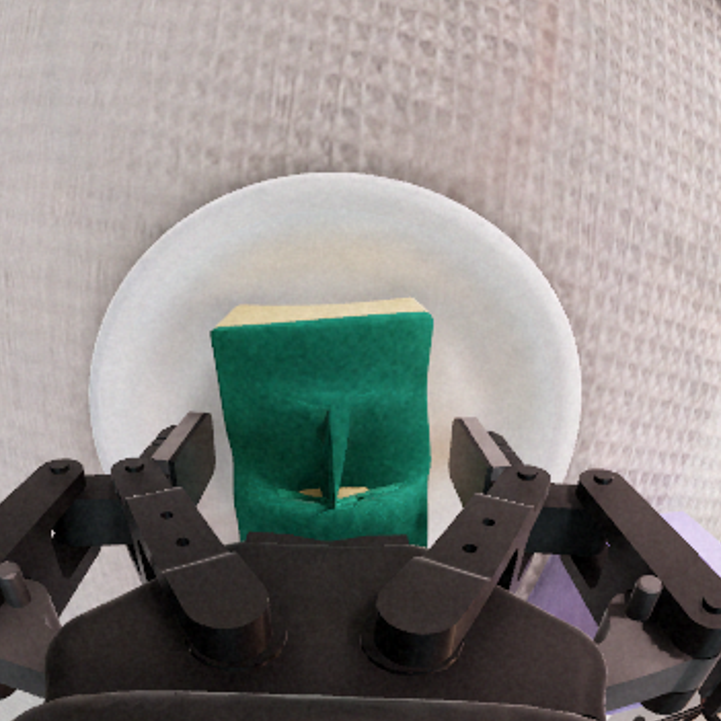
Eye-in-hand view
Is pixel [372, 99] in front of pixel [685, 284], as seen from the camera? Yes
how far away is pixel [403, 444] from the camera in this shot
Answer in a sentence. The camera depth at pixel [403, 444] is 139 millimetres.
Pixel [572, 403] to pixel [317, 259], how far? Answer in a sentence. The distance of pixel [572, 403] from pixel [317, 259] is about 101 millimetres.
